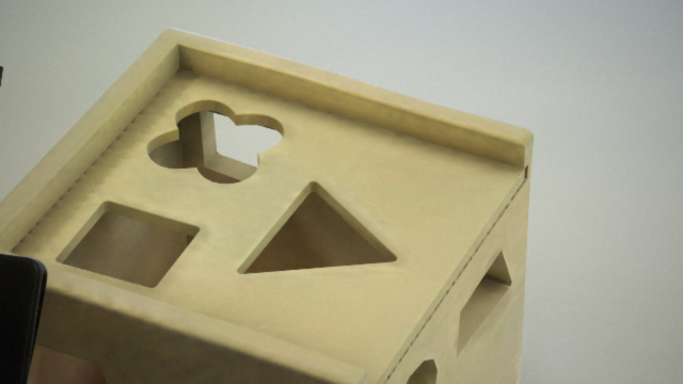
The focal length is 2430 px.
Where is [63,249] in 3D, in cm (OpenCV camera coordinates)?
(-8.8, 1.8, 76.8)

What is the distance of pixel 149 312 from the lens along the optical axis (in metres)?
0.73

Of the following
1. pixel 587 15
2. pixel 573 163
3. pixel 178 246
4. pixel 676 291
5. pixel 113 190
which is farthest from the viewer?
pixel 587 15

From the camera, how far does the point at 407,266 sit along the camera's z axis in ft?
2.50

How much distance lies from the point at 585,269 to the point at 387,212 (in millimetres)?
199

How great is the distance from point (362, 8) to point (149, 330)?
1.339ft

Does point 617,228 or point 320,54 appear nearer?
point 617,228

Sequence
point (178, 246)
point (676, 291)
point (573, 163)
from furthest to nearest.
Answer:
point (573, 163) > point (676, 291) > point (178, 246)

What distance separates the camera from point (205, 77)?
842mm

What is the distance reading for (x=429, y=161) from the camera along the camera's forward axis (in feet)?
2.64

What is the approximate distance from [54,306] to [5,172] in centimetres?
28.2

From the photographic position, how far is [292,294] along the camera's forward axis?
75.1 cm

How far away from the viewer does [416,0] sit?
3.653 ft

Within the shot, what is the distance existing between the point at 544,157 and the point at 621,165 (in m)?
0.03

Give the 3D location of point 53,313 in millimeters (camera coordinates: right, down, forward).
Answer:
(-88, 37, 741)

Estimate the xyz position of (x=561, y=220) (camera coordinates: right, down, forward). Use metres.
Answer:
(0.089, 0.011, 0.987)

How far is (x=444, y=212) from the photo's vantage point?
30.83 inches

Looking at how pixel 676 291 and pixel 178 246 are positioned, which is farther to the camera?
pixel 676 291

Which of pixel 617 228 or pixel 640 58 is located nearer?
pixel 617 228

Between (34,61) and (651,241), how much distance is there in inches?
11.37

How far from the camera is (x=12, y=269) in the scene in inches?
26.20

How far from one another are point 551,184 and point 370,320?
0.28 m

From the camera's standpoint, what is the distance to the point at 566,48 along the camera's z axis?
3.554ft
